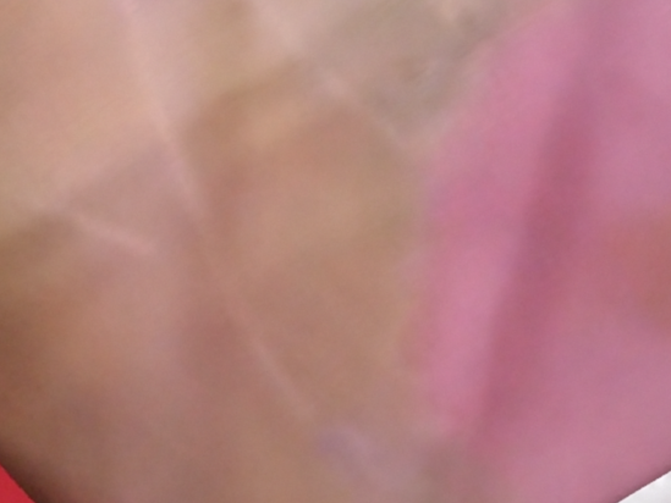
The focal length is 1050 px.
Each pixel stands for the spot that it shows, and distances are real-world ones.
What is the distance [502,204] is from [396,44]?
3.0 centimetres

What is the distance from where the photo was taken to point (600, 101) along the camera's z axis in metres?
0.165

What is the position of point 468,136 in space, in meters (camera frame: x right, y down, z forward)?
(0.021, -0.018, 0.166)

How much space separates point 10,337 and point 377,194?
6.5 centimetres

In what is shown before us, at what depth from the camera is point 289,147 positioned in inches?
6.60

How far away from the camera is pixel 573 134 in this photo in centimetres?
16.5

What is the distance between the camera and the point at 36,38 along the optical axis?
0.168m

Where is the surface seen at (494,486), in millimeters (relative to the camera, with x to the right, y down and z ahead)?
(25, 38, 170)

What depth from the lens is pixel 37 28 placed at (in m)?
0.168

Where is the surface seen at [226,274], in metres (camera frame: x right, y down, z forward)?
(-0.018, 0.004, 0.170)

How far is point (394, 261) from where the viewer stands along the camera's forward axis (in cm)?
16.8

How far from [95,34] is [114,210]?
0.029 m

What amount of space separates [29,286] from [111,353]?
0.057ft

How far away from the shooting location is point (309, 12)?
16.6cm

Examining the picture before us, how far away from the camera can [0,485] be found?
171mm

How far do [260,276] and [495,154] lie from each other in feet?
0.138

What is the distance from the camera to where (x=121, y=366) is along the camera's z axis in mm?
172

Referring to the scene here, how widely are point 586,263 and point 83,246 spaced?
0.081 metres
